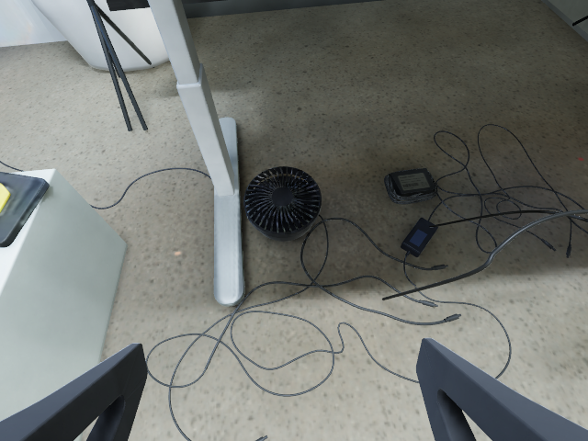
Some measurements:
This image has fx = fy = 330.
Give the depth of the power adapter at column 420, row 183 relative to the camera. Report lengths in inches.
Roughly 37.2in.
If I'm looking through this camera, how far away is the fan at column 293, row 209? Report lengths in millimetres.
Looks like 841mm.
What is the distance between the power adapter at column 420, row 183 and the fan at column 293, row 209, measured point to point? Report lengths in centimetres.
I'd say 38.6cm.
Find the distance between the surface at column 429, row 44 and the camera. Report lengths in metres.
The surface at column 429, row 44 sits about 1.389m away.
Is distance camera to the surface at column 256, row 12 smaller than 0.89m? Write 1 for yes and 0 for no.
0
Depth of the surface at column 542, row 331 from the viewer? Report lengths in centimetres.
It's 73.8cm away.
